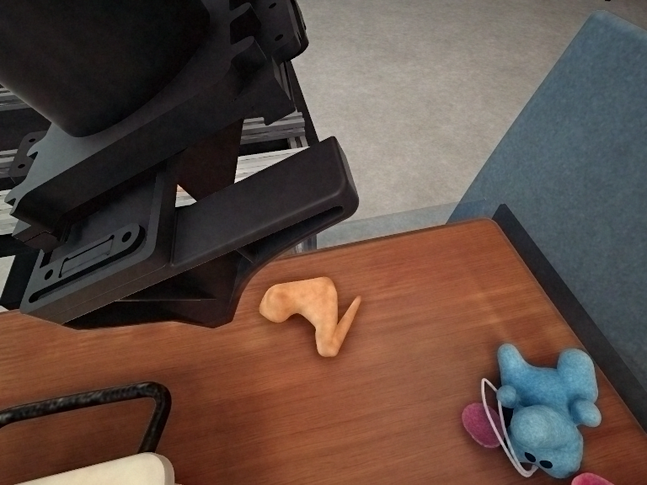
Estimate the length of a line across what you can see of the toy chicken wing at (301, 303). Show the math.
True size ≈ 6.2 cm
Opposite edges: (271, 287), (348, 329)
Apparent size = sqrt((348 - 271)^2 + (329 - 287)^2) = 88 px
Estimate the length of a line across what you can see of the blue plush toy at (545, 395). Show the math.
True size ≈ 7.2 cm
Opposite edges: (509, 459), (573, 348)
Apparent size = sqrt((573 - 509)^2 + (459 - 348)^2) = 128 px
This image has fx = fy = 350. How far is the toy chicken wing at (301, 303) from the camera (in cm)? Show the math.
Distance from the camera = focal length * true size / apparent size = 350 * 6.2 / 88 = 24.7 cm
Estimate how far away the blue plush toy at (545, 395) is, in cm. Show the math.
Distance from the camera = focal length * true size / apparent size = 350 * 7.2 / 128 = 19.7 cm
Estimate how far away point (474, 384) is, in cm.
23.2
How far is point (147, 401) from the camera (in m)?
0.226
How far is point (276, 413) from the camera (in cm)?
22.2
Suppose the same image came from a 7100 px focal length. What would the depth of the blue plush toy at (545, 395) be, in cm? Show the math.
Distance from the camera = focal length * true size / apparent size = 7100 * 7.2 / 128 = 399.4 cm
